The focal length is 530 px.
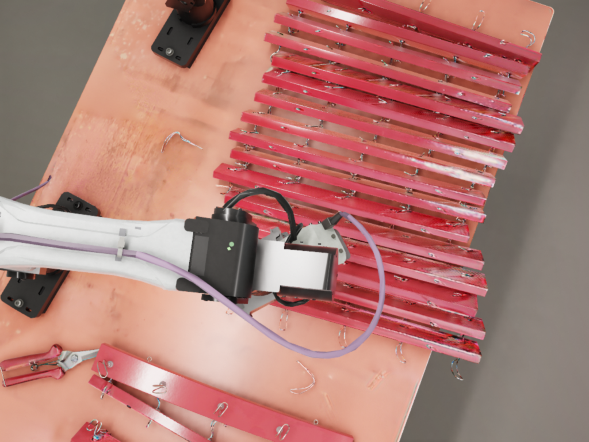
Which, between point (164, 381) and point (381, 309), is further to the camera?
point (164, 381)

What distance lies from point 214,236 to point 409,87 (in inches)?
20.28

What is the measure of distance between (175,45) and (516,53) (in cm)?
55.2

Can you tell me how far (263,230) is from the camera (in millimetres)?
800

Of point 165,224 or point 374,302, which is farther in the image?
point 374,302

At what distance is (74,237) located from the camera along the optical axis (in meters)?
0.429

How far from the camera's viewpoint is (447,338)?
786 millimetres

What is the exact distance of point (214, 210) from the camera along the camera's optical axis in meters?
0.492

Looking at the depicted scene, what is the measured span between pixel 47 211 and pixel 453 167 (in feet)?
1.915

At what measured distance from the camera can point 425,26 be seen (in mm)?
855

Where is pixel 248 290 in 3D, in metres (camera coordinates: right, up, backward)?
(-0.042, -0.064, -0.478)

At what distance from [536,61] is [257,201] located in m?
0.492

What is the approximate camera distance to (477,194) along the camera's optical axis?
800 millimetres

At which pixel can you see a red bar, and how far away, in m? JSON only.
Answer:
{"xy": [164, 385], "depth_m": 0.784}

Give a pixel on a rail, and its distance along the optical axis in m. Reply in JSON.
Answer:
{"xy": [255, 181], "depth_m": 0.818}

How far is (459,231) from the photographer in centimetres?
79.2

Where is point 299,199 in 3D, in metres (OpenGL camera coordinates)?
(0.008, 0.033, -0.814)

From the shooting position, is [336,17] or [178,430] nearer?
[178,430]

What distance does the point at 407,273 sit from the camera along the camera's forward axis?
78.5 cm
